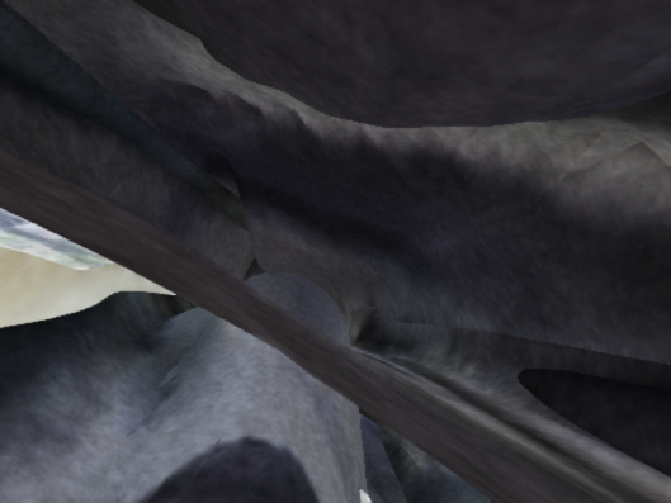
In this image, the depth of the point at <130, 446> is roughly 8.2 centimetres.
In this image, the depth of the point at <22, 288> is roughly 59.0 centimetres.
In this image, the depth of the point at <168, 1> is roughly 7.2 centimetres.
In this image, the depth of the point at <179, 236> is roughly 19.1 centimetres.
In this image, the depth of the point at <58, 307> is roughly 58.9 centimetres.
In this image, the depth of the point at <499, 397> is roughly 10.7 centimetres.
